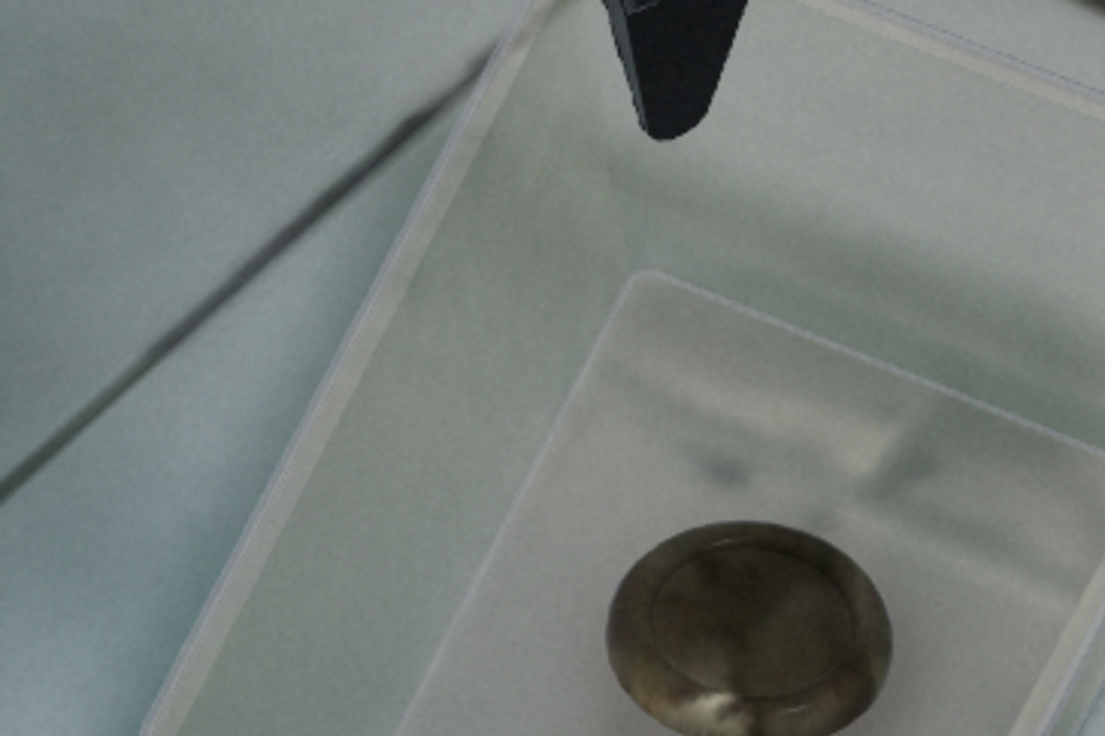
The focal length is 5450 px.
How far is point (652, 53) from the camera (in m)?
0.646
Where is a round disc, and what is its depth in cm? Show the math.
Location: (809, 649)
Edges: (605, 636), (893, 636)
Size in pixels = 893 - 605 = 288 px
Real size ≈ 4.3 cm
Distance = focal length * real size / size in pixels = 5450 * 4.3 / 288 = 81.4 cm
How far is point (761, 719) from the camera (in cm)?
79.5
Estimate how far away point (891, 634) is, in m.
0.811
